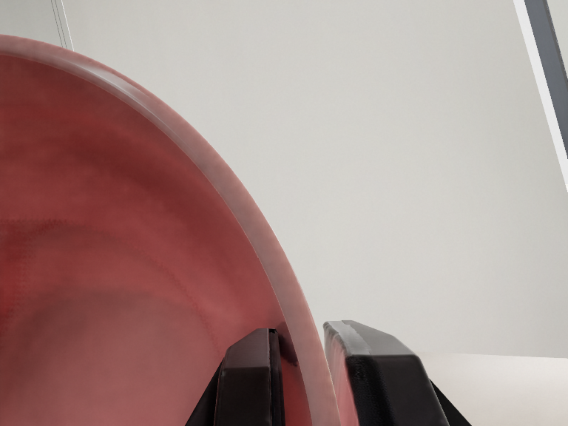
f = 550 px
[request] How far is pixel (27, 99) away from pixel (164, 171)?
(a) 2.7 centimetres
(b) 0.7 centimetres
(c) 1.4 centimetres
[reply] a
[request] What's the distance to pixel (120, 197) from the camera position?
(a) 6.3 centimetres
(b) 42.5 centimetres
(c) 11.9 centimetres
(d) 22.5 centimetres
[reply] c
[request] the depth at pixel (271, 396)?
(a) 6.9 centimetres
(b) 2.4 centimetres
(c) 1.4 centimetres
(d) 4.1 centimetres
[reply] a
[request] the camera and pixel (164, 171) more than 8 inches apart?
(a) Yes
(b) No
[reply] b
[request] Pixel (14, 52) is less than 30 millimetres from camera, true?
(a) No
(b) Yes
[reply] a
